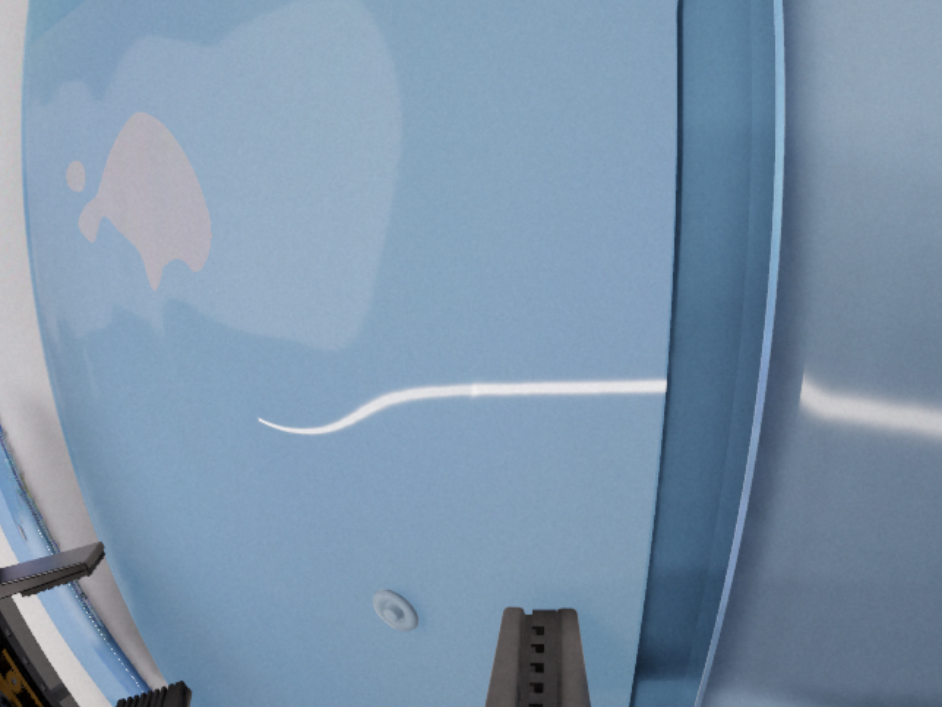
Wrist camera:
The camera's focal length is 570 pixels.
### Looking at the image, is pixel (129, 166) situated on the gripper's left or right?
Left.

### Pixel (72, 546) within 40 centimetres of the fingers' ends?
Yes.

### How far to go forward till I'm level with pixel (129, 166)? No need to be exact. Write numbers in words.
Four centimetres.

